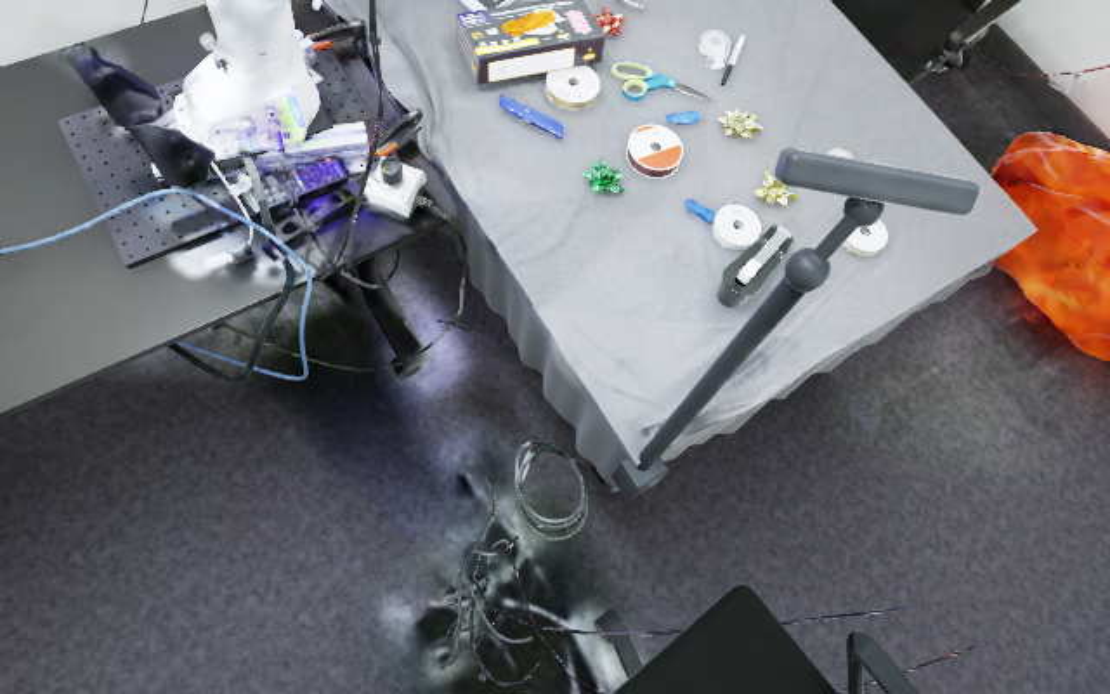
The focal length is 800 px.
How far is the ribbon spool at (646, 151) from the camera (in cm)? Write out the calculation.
Actual size ≈ 10.2 cm
Edge pixels: (626, 151), (682, 151)
Size in pixels = 682 - 626 = 56 px
Depth = focal length × actual size / size in pixels = 800 × 10.2 / 56 = 145.7 cm
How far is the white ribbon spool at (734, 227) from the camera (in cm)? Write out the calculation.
Actual size ≈ 8.3 cm
Edge pixels: (719, 243), (751, 211)
Size in pixels = √((751 - 719)² + (243 - 211)²) = 45 px
Depth = focal length × actual size / size in pixels = 800 × 8.3 / 45 = 147.6 cm
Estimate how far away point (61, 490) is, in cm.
176.1
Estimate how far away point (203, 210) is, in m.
1.263
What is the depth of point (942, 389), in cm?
215.2
